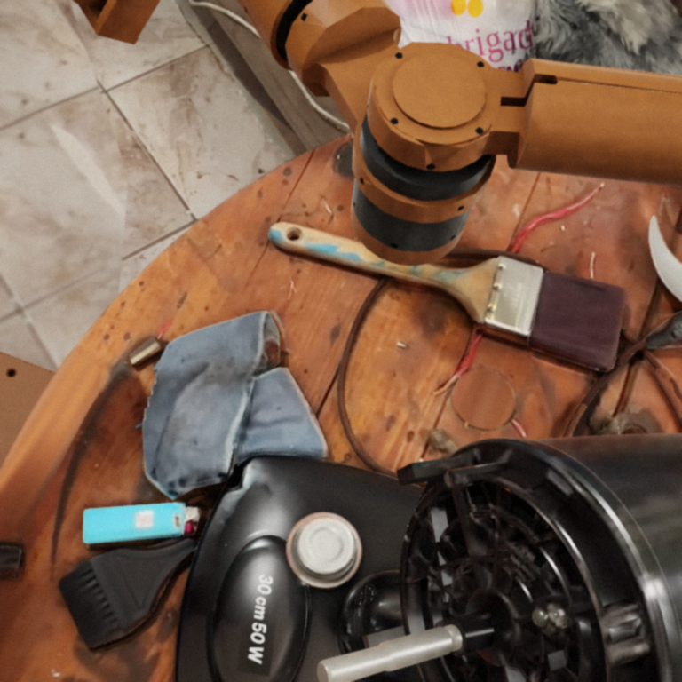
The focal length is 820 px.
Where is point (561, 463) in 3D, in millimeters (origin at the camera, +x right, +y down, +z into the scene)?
(63, 35, 232)

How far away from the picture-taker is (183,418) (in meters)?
0.546

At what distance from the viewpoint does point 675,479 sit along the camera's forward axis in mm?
244

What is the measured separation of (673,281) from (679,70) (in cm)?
81.0

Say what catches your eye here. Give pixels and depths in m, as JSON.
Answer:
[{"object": "silver fan blade", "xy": [672, 278], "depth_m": 0.677}, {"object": "wooden paint brush", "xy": [577, 313], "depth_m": 0.648}, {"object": "light blue lighter", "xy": [97, 527], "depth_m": 0.541}, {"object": "blue cloth", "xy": [192, 426], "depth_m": 0.545}, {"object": "grey cap", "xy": [316, 549], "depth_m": 0.515}, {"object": "black small brush", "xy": [107, 615], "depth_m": 0.528}]

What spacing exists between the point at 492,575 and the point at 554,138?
0.207m

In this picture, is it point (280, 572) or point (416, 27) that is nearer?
point (280, 572)

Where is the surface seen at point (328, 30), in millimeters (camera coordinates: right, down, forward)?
(-7, -158, 417)

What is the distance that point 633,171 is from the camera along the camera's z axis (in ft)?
1.238

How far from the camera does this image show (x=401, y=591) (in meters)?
0.284

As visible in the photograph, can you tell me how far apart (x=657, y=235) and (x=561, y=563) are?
53.2cm

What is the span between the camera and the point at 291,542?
526mm

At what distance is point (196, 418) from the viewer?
0.547m

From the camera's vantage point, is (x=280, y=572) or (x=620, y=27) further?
(x=620, y=27)

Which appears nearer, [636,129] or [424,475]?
[424,475]

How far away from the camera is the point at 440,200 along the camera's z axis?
1.310ft

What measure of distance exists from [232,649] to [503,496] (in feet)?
1.046

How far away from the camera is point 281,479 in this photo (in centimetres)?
55.7
